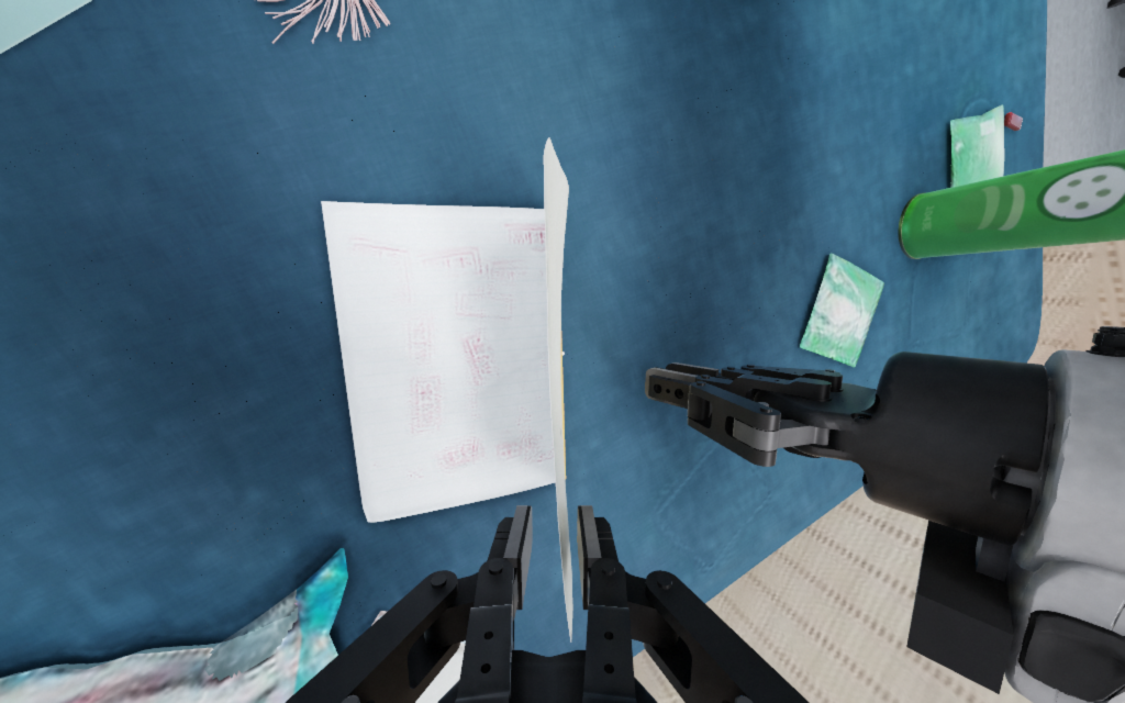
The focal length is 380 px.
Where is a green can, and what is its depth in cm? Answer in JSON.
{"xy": [961, 226], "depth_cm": 36.0}
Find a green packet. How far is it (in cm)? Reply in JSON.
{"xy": [841, 336], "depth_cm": 38.7}
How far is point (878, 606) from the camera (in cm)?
53.0
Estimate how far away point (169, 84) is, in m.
0.195
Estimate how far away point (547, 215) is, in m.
0.135
